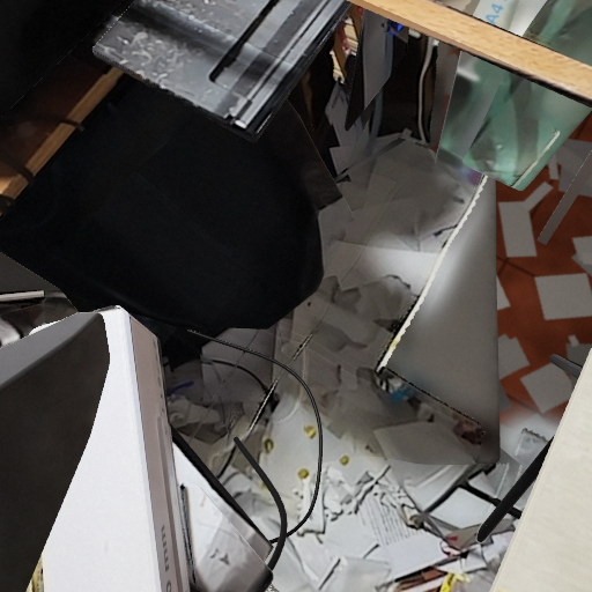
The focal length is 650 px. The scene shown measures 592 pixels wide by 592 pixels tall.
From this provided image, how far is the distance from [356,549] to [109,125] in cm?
76.9

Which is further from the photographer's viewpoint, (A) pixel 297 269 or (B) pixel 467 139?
(B) pixel 467 139

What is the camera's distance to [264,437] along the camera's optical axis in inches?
43.87

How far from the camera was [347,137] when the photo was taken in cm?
144.8

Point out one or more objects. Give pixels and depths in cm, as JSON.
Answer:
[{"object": "wooden stick", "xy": [563, 72], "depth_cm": 33.6}]

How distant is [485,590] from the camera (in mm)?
1032

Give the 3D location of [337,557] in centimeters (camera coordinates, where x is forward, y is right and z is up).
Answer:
(107.6, 6.8, -43.4)

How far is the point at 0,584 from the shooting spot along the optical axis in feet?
0.269

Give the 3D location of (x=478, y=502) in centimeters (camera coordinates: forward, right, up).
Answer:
(104.0, 29.2, -33.1)

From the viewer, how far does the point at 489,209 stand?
1200mm

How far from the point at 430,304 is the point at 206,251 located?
1.363 ft

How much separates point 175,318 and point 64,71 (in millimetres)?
414

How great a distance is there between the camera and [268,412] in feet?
3.756

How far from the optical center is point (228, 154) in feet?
3.193

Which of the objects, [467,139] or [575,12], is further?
[467,139]

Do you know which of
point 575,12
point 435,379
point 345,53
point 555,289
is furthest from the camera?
point 345,53

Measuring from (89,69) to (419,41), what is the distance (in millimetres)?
1180

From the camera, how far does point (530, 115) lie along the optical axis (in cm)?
81.9
